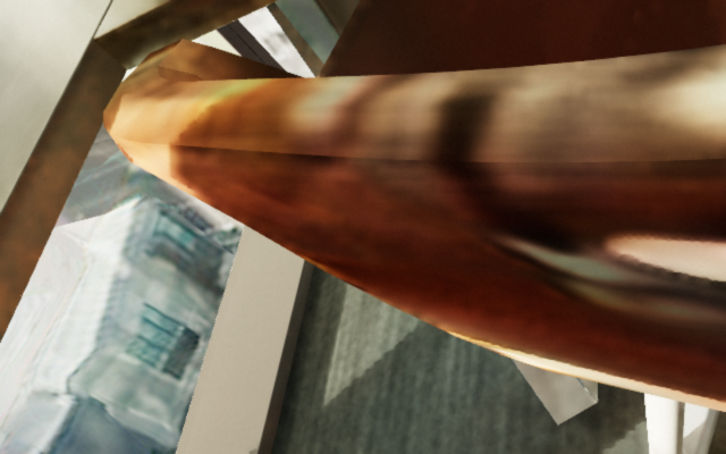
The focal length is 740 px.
what depth is point [327, 154] at
In centimetres, please.
That's 19.3 centimetres.
Estimate the distance between the camera and point [556, 23]. In centimetres, please.
I'd say 63.7 centimetres.
From where the camera stands, is point [428, 74] or point [584, 447] closer?
Point [428, 74] sits closer.
How far from point [13, 140] is point [404, 185]? In centimetres, please.
Best guess: 31.1 centimetres.
Please report the distance between the lens and point [13, 140]. In centimetres, please.
It's about 41.4 centimetres away.
Estimate the distance between the camera and point [404, 185]. In centimetres, please.
Roughly 18.4 centimetres from the viewpoint.
